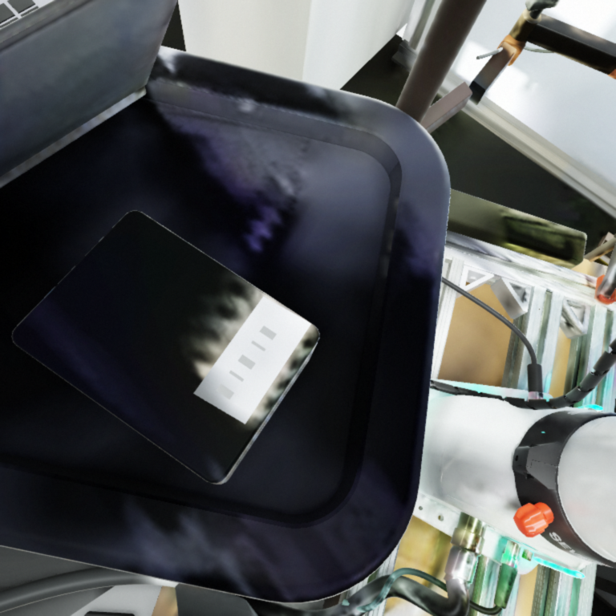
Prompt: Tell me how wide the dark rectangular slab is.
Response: About 15.6 cm.

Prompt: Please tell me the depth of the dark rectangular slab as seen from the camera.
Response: About 28.9 cm.

